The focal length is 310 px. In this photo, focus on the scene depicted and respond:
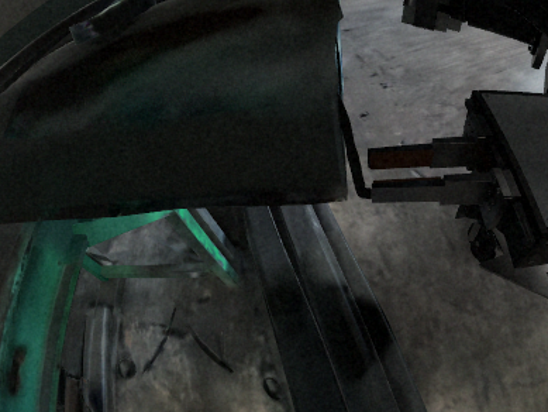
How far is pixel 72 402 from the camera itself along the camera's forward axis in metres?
0.827

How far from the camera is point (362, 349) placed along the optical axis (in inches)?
25.45

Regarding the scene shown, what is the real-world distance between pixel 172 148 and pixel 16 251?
304mm

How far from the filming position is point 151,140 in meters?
0.203

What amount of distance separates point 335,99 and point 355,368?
0.641m

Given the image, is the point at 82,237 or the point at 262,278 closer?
the point at 82,237

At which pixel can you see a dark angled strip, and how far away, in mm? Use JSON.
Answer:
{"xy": [344, 126], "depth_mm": 176}

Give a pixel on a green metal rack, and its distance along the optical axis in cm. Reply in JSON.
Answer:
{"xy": [41, 246], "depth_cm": 36.3}

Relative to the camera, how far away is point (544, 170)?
145 millimetres

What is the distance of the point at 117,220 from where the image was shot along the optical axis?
19.62 inches

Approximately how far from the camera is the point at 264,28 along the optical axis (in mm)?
155

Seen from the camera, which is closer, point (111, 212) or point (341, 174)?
point (341, 174)

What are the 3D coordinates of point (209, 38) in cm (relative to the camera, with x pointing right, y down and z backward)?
(-4.2, -9.7, -16.4)

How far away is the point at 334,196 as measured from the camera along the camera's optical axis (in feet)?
0.746

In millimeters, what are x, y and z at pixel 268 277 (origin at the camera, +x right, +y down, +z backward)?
(-18, 187, -812)

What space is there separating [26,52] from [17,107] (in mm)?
646

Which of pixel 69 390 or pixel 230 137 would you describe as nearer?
pixel 230 137

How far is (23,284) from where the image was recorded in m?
0.319

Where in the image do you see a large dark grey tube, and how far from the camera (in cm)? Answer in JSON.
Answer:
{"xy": [148, 86], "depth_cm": 17.9}

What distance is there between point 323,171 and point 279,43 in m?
0.092
